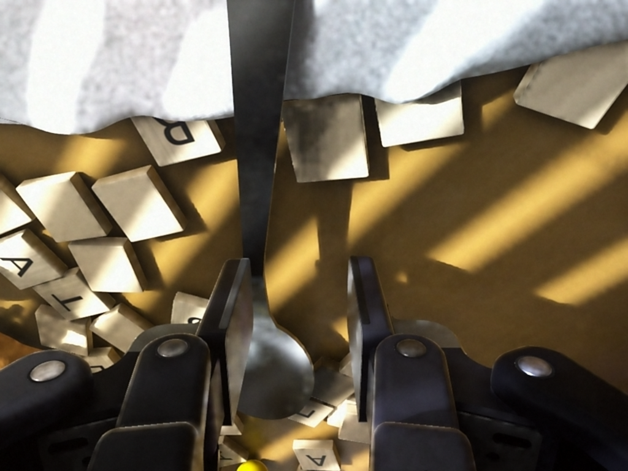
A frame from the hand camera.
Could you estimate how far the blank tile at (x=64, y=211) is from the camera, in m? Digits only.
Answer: 0.135
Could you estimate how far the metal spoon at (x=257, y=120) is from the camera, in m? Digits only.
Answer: 0.101
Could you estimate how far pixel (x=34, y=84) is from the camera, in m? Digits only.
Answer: 0.108
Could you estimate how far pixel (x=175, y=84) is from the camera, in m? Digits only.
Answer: 0.100
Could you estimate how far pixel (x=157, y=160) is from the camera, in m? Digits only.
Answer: 0.120
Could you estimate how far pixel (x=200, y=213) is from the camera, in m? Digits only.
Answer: 0.136
